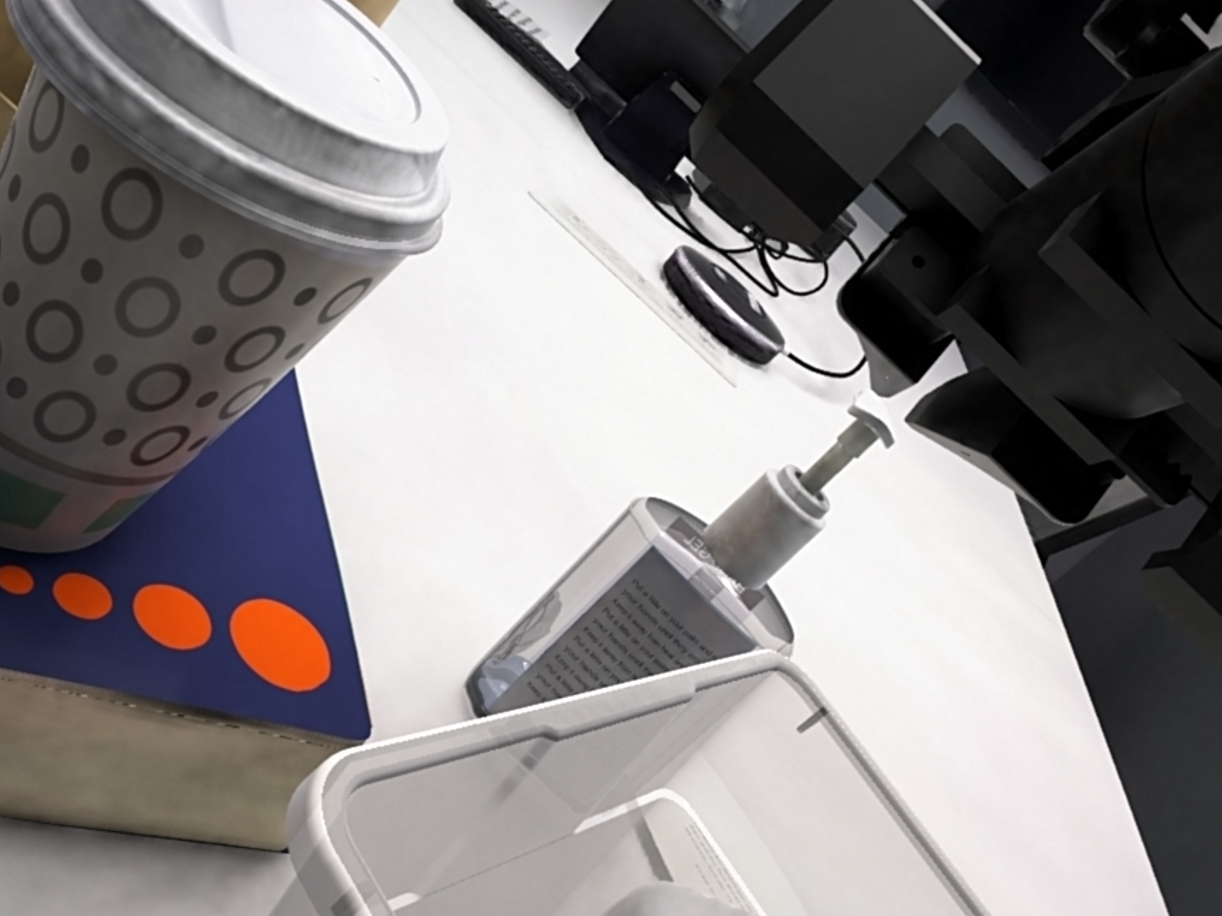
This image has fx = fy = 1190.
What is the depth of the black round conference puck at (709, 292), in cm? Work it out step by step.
Physical span ~ 13.4 cm
Edges: (671, 254), (774, 357)
Span in the image = sqrt((774 - 671)**2 + (357 - 254)**2) = 146 px
Depth = focal length * physical span / span in the image = 1190 * 13.4 / 146 = 109.2 cm
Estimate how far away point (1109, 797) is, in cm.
91.7
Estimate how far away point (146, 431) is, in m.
0.251
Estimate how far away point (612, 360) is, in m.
0.822
